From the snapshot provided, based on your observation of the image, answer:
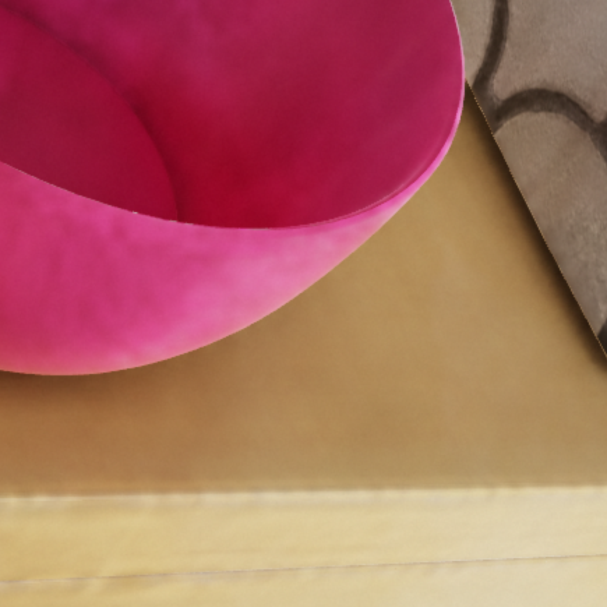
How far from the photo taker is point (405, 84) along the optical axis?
13.24 inches

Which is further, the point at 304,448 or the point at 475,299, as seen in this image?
the point at 475,299

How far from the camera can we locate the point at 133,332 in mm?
292

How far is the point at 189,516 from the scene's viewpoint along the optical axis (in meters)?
0.323

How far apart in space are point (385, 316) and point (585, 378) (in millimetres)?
40

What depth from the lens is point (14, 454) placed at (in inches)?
12.15

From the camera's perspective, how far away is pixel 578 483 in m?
0.364

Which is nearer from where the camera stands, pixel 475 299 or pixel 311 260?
pixel 311 260

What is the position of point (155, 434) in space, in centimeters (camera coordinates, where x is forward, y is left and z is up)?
(32.4, 2.1, -1.9)

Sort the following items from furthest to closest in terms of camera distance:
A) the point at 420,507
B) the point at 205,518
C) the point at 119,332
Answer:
1. the point at 420,507
2. the point at 205,518
3. the point at 119,332

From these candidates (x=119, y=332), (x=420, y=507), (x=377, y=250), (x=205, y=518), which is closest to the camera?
(x=119, y=332)

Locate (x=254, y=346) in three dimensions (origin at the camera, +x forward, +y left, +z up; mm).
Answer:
(347, 8, -7)

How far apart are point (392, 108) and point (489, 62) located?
0.257 ft

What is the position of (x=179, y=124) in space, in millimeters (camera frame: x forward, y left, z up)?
(365, 20, 29)

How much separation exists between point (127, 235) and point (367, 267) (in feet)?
0.353

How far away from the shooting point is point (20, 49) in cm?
36.0

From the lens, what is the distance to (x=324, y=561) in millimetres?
350

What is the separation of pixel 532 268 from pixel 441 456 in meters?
0.057

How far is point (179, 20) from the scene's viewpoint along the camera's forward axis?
14.46 inches

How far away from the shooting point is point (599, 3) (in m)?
0.387

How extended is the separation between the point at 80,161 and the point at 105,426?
0.050 meters

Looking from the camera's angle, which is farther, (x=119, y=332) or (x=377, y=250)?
(x=377, y=250)

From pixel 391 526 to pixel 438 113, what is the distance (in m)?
0.069
